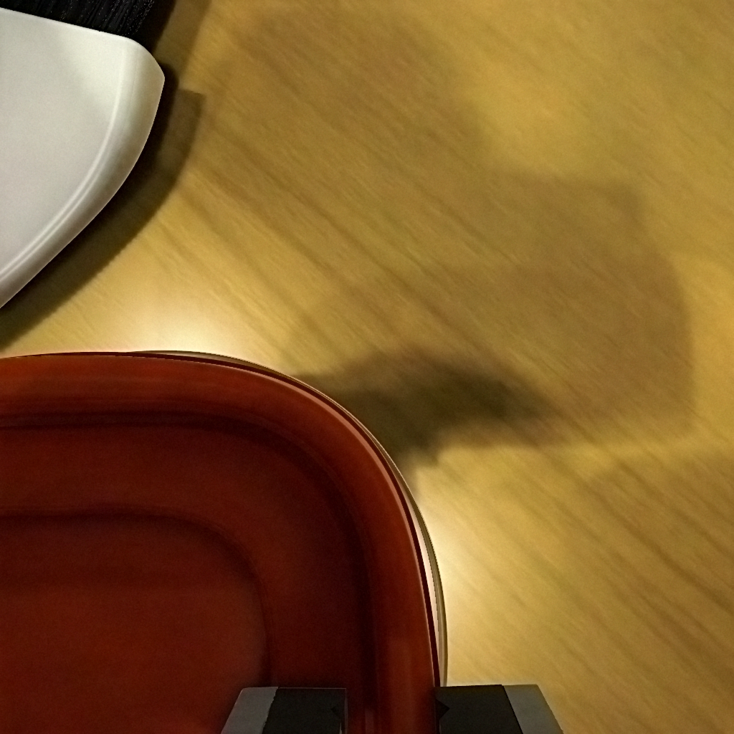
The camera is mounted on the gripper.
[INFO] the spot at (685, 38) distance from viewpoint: 18cm
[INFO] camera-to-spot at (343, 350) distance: 18cm
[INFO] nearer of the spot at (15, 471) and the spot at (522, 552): the spot at (15, 471)
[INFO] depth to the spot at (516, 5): 19cm
